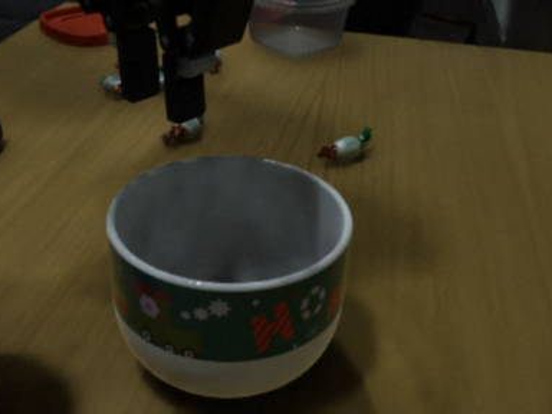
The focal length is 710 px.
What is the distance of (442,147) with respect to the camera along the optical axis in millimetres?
617

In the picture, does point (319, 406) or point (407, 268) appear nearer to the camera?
point (319, 406)

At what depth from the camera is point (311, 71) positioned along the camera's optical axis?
0.76m

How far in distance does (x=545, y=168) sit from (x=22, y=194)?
41.9 cm

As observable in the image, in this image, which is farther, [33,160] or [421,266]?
[33,160]

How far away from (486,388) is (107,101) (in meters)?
0.44

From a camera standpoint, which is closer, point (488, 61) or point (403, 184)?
point (403, 184)

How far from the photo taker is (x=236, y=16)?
0.32m

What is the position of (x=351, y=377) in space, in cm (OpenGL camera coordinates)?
(4.0, -9.1, -37.6)

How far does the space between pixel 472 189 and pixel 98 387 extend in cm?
33.1

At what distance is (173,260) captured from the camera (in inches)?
16.17

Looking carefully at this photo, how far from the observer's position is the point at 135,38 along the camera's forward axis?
369mm

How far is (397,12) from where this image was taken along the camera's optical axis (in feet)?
3.38

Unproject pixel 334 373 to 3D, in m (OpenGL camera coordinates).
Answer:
(0.031, -0.089, -0.379)

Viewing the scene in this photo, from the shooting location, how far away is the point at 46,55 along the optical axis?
2.490ft

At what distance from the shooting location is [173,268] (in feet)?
1.35

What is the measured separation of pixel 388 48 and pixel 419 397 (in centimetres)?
55.4
